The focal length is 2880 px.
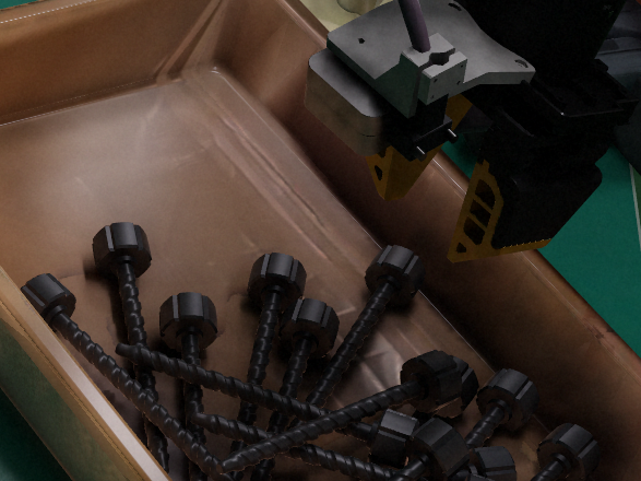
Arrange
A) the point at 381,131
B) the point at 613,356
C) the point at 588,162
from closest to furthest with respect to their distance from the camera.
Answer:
the point at 381,131 < the point at 588,162 < the point at 613,356

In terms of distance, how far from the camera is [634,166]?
1.501m

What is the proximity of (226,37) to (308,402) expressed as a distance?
0.864ft

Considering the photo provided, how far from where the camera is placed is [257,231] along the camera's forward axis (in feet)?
4.546

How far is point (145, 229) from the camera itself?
4.482ft

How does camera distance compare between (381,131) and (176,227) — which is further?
(176,227)

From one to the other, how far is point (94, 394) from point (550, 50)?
0.769 ft

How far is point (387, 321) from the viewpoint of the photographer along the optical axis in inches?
53.57

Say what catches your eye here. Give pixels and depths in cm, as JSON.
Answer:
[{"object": "black rod", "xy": [390, 273], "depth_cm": 135.6}]

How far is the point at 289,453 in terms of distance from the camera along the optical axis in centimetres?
124.6

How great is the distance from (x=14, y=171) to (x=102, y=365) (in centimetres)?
14.6

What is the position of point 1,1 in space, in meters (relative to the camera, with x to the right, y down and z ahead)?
(-0.163, -0.122, 1.475)

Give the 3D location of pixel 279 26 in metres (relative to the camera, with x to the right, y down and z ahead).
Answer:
(-0.021, -0.106, 1.431)

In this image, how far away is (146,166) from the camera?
140.0 cm

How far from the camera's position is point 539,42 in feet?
3.815

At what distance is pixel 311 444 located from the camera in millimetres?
1249

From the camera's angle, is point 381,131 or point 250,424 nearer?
point 381,131

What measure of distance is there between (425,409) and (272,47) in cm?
23.8
